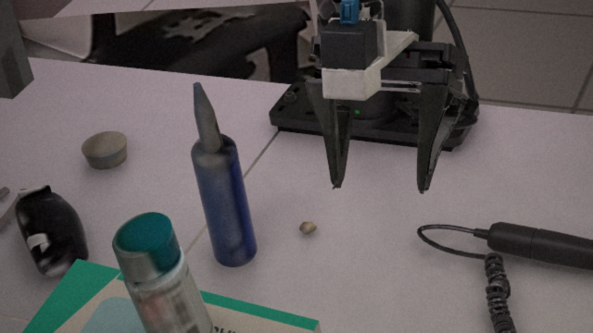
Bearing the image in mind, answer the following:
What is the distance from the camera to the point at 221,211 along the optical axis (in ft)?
3.328

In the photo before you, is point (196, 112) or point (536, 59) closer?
point (196, 112)

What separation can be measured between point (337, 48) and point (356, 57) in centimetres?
1.3

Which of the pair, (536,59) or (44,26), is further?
(536,59)

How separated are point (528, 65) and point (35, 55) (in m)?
1.111

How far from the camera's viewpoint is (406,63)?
0.829 meters

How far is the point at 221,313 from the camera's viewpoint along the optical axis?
755 mm

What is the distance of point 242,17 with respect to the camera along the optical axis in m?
2.134

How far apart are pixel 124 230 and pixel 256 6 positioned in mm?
1477

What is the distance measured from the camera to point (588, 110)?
2539mm

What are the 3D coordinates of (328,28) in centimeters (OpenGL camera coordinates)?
(2.0, 8.7, -76.9)

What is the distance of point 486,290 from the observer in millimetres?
948

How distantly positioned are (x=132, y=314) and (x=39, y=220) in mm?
351

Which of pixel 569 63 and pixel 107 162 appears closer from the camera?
pixel 107 162

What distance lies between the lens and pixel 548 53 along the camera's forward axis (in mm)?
2752

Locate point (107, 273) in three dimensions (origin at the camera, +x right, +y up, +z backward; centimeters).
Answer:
(-12.5, -7.1, -80.9)

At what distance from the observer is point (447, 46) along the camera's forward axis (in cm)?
82.2

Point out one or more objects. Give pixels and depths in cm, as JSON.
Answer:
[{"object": "black looped cord", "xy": [436, 244], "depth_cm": 101.4}, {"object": "blue cylinder", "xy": [227, 173], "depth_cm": 99.7}, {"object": "black rotary handpiece", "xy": [559, 245], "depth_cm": 97.4}, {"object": "shallow cup", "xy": [110, 143], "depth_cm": 121.0}]
